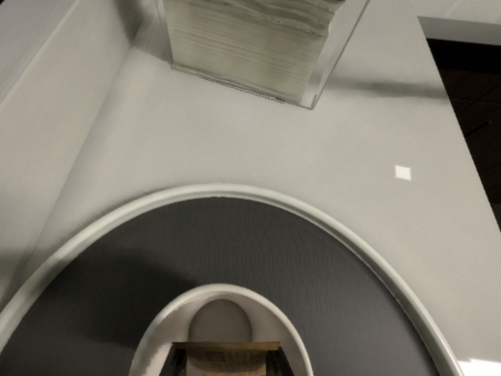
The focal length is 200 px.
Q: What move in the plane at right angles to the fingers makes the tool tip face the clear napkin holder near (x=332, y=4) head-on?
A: Right: 11.6 cm / up: 29.8 cm
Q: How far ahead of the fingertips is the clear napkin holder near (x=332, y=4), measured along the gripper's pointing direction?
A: 10.3 cm
